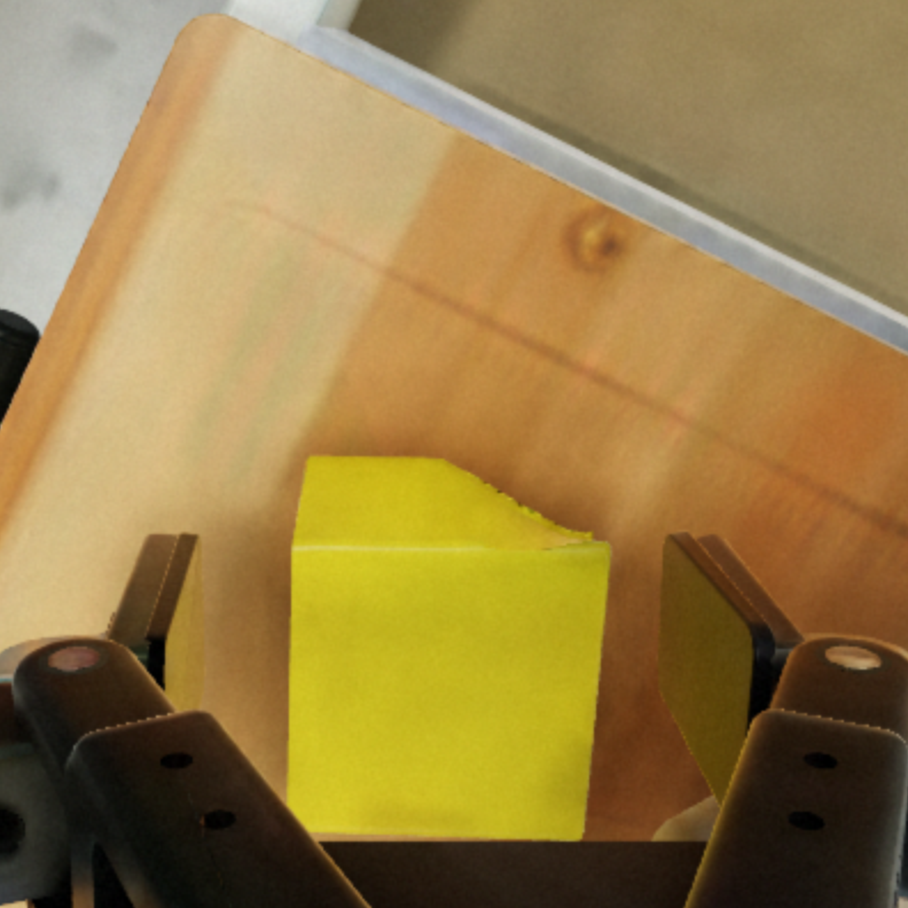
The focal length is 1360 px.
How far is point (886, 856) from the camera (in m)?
0.090
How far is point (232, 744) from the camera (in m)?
0.104
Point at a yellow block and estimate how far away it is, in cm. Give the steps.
Position in the image: (457, 652)
Endpoints: (441, 836), (453, 465)
Size in the image = √((453 − 441)² + (836 − 465)²) = 371 px
Real size ≈ 4.9 cm
Distance from the camera = focal length × real size ÷ size in the image = 1360 × 4.9 ÷ 371 = 18.0 cm
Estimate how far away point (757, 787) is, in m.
0.098
